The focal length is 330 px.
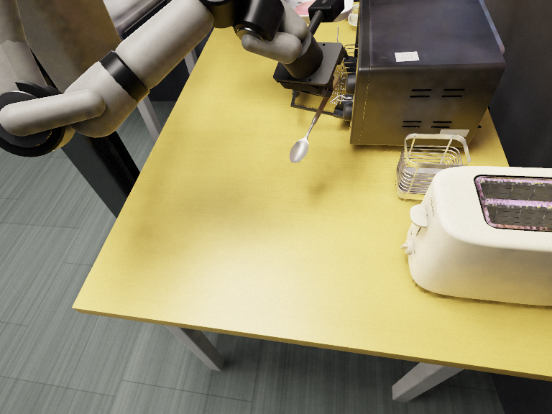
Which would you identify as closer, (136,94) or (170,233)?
(136,94)

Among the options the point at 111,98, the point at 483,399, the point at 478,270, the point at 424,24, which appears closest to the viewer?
the point at 111,98

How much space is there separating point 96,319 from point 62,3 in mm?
1194

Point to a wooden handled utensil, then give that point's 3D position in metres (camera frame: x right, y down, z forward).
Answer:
(302, 150), at (0.045, -0.097, 0.579)

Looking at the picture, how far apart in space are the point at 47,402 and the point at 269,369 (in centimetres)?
82.2

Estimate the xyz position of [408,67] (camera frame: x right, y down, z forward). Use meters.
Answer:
(0.225, -0.239, 0.589)

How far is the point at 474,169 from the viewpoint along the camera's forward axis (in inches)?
18.77

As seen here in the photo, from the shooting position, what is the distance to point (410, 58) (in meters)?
0.601

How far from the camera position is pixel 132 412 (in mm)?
1107

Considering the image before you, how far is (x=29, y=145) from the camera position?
1.236ft

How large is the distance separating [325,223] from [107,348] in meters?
1.110

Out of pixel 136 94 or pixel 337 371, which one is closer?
pixel 136 94

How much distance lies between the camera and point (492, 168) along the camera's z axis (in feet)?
1.560

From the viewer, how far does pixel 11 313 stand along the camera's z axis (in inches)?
53.71

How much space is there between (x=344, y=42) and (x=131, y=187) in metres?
0.796

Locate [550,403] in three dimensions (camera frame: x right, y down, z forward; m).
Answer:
(0.679, 0.490, 0.850)

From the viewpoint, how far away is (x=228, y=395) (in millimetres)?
1126

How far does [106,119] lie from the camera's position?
40.1 centimetres

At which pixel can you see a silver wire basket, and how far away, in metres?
[420, 175], 0.684 metres
